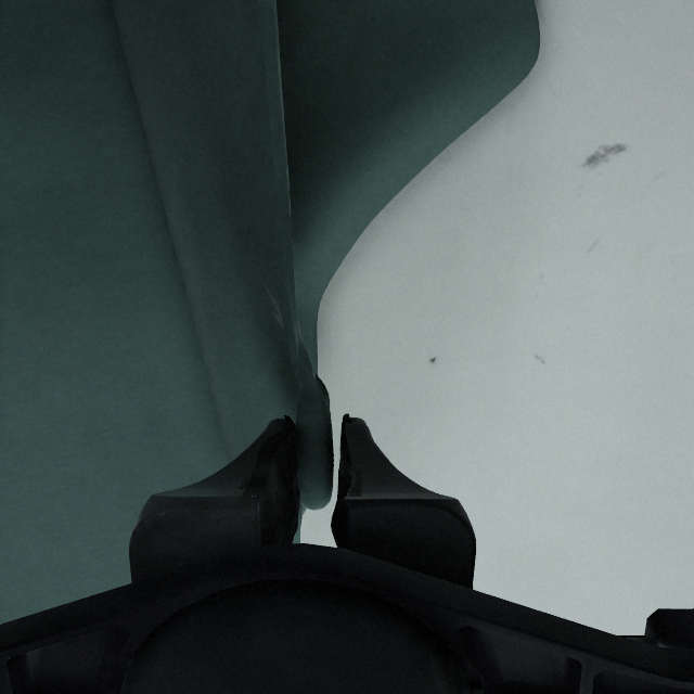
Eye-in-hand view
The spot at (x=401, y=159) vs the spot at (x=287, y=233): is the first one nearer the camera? no
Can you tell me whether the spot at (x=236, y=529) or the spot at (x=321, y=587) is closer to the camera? spot at (x=321, y=587)
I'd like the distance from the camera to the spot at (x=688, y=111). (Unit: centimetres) 34.7
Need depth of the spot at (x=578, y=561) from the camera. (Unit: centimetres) 39.2
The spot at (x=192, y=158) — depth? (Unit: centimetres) 22.4
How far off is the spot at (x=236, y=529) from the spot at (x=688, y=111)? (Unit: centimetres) 28.9
